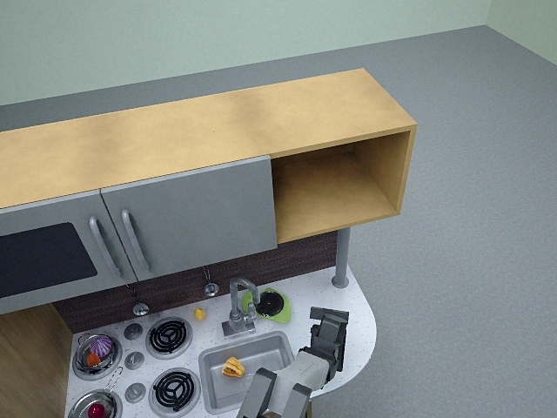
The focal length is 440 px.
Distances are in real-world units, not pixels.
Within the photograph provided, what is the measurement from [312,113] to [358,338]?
2.237 ft

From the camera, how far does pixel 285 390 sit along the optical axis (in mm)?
698

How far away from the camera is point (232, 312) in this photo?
1204mm

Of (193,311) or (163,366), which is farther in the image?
(193,311)

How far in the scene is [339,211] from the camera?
96.2 cm

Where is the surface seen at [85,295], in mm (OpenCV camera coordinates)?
(-524, 236, 1192)

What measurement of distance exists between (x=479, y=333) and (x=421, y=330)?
0.775 feet

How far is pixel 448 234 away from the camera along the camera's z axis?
2.235 metres

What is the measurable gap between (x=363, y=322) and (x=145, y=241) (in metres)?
0.723

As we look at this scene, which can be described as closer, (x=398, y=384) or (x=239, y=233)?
(x=239, y=233)

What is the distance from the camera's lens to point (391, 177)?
3.069 feet

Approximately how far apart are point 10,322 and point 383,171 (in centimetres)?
86.8

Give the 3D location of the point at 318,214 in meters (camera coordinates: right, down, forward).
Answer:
(0.086, 0.012, 0.957)

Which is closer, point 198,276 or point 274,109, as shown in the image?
point 274,109

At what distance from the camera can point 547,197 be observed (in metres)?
2.402

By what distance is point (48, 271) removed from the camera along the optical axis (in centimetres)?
77.9

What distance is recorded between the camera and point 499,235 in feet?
7.263
